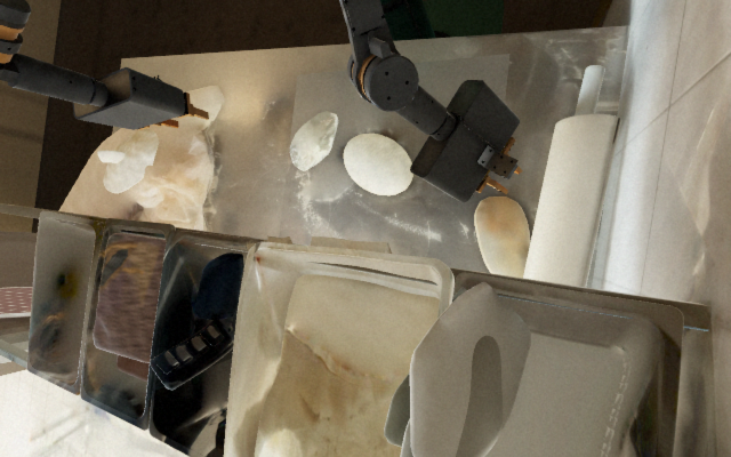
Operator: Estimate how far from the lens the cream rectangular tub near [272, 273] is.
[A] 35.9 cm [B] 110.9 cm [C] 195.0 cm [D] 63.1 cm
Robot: [A]
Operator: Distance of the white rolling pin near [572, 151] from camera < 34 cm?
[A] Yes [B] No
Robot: [B]
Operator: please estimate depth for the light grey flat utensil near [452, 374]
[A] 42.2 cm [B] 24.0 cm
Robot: [B]
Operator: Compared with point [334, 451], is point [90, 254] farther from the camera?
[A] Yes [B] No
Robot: [A]
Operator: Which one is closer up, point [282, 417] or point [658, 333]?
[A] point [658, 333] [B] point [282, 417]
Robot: [A]
